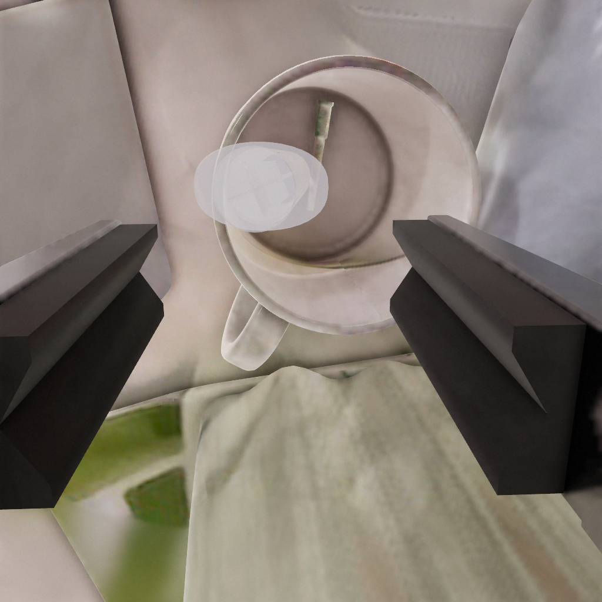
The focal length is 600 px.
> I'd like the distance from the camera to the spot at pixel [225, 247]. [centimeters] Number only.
18.2
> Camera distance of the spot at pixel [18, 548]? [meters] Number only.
0.324
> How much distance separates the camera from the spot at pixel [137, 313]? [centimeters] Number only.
11.3
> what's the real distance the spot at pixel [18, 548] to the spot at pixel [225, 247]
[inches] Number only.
9.6
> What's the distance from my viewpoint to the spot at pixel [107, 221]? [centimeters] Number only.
12.2
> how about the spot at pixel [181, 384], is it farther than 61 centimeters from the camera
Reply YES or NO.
NO.
